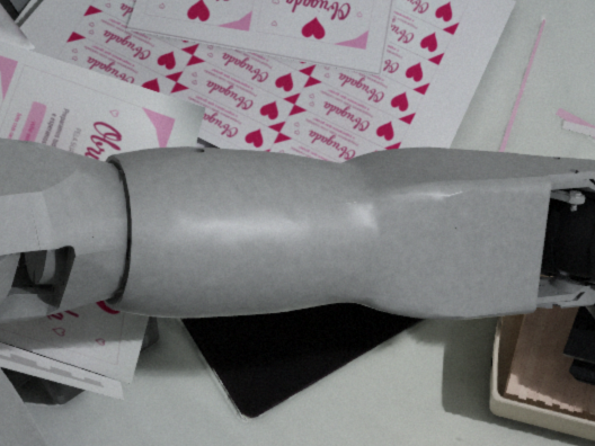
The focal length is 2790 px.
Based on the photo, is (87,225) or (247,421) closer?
(87,225)

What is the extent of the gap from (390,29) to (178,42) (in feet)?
0.523

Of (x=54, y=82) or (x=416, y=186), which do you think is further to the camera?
(x=54, y=82)

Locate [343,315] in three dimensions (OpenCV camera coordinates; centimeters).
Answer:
(3.4, 6.9, 205.8)

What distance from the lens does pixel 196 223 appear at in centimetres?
167.5

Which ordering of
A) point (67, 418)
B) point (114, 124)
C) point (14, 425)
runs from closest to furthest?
point (14, 425)
point (114, 124)
point (67, 418)

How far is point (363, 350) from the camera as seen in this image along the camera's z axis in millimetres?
2052

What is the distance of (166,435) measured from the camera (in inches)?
80.13

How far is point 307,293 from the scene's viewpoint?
1.719 meters

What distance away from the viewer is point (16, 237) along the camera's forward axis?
163.6 cm

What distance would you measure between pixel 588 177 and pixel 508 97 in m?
0.335

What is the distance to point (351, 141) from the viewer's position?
2.063 m

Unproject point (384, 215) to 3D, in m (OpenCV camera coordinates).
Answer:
(0.054, -0.005, 1.720)

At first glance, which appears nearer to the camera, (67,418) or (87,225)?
(87,225)

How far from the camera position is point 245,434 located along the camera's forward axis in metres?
2.037

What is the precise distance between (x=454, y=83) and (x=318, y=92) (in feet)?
0.338

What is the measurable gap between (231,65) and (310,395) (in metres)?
0.252

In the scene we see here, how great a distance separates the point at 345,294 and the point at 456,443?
0.337 m

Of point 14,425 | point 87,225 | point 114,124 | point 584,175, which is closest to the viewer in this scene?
point 14,425

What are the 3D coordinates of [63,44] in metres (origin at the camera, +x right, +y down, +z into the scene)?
(-0.174, -0.133, 2.070)

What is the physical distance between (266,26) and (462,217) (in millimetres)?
401

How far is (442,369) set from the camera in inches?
80.77

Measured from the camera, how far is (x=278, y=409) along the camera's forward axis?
204.2 cm
